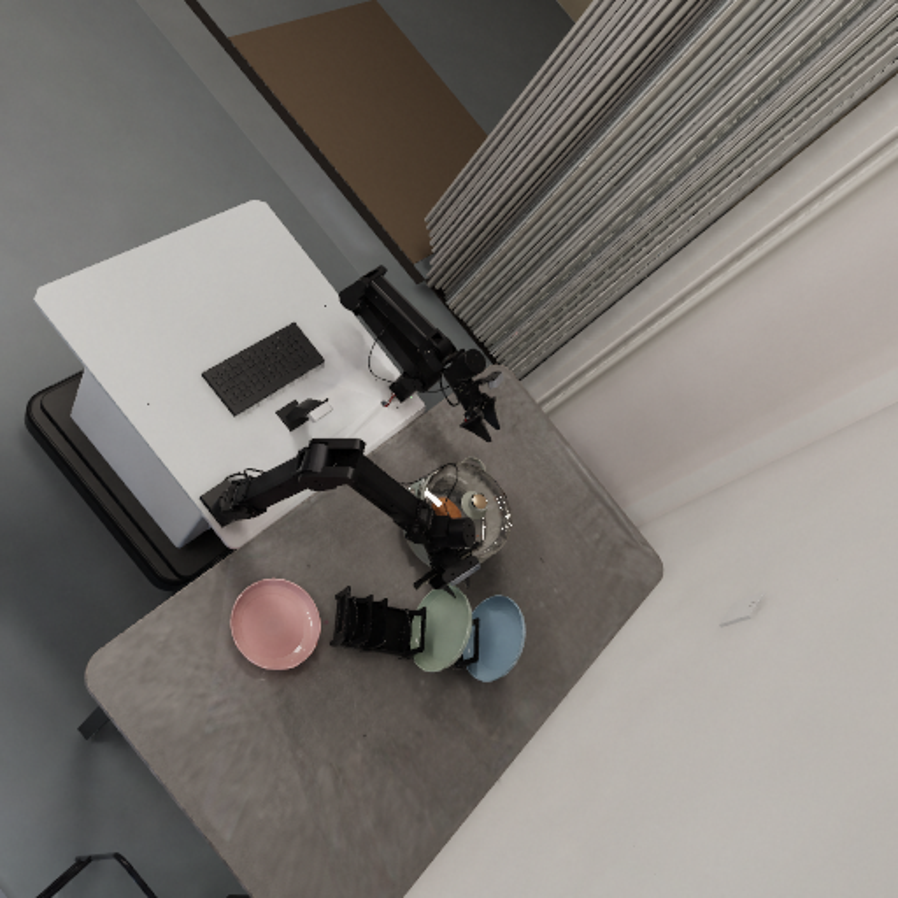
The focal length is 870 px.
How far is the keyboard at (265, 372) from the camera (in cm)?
207.8
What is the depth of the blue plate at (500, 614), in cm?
197.8
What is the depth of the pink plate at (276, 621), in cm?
187.1
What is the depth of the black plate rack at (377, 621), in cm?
188.2
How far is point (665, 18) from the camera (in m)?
2.393
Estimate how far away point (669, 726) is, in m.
1.612
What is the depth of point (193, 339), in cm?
203.0
